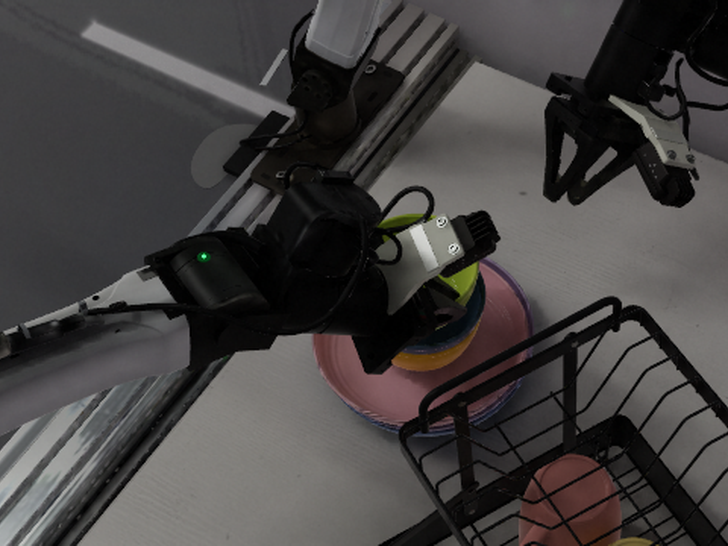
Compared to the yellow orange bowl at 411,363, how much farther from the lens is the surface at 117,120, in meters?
Estimated 0.30m.

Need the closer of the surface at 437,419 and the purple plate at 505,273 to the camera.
the surface at 437,419

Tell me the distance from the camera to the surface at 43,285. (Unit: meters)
I'd estimate 1.28m.

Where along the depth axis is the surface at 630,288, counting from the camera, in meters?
1.21m, roughly.

